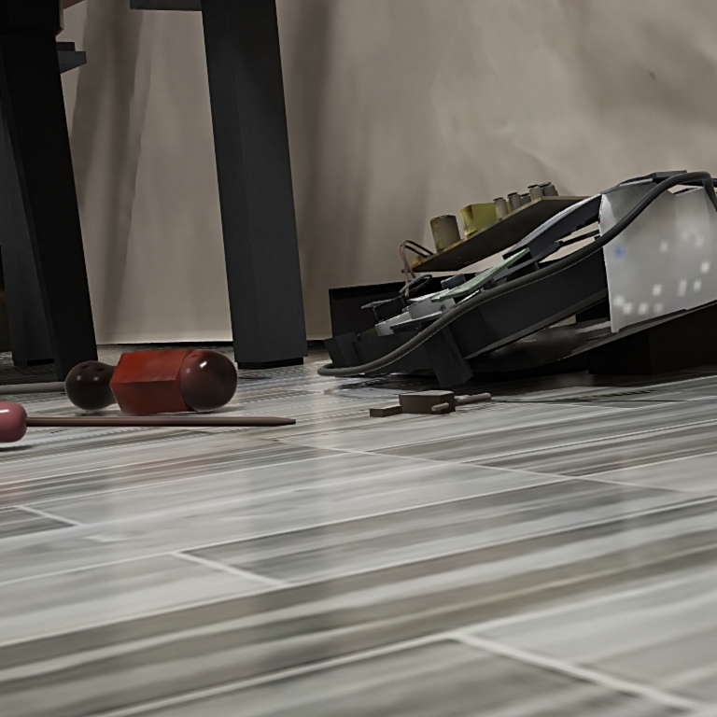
Out of the reddish-brown handled screwdriver near [174, 377] and the pink handled screwdriver near [20, 421], which one is the farther away?
=> reddish-brown handled screwdriver
In this picture, how far from the camera is the open black disc player near [626, 310]? Measure in centimeters. Number only.
=> 72.9
Which of pixel [358, 422] and pixel [118, 311] is the camera farther from?
=> pixel [118, 311]
Estimate how far from the lens pixel [427, 99] is. Measure in centimeters. Number only.
=> 118.9
Okay, how far behind pixel [47, 592] does pixel [132, 117] sit? Measure in centimeters. Number only.
=> 143.4
How much distance lies between pixel [47, 592] and the open black disc player near [626, 310], point to point? Measure in centimeters. Number only.
=> 43.3
